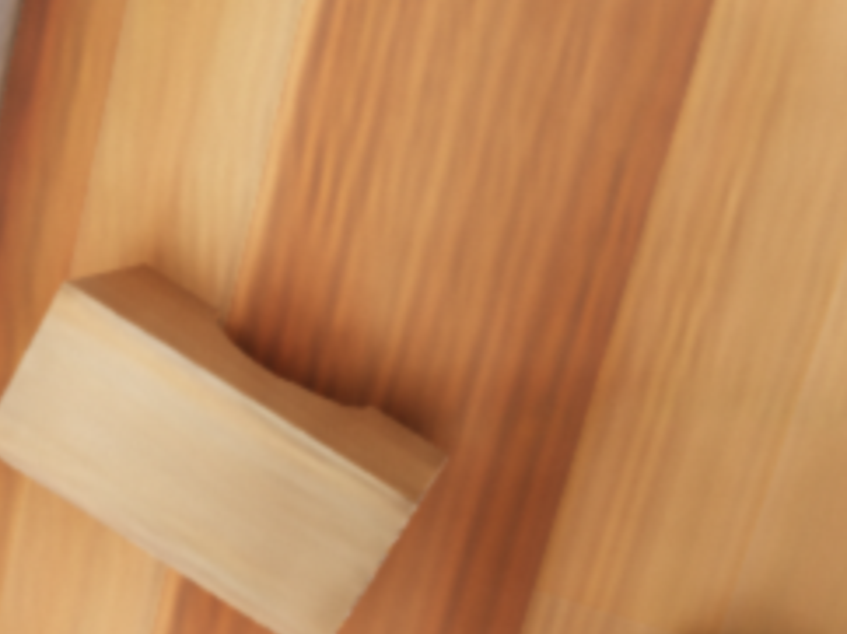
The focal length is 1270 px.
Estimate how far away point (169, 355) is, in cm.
18.2
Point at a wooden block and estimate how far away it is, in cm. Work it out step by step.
Pixel: (229, 488)
Edges: (35, 337), (384, 558)
Span in pixels = √((384 - 35)² + (558 - 337)²) = 413 px
Physical span ≈ 6.0 cm
Distance from the camera = focal length · physical span / span in pixels = 1270 · 6.0 / 413 = 18.5 cm
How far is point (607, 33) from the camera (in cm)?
19.6
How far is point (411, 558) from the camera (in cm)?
21.4
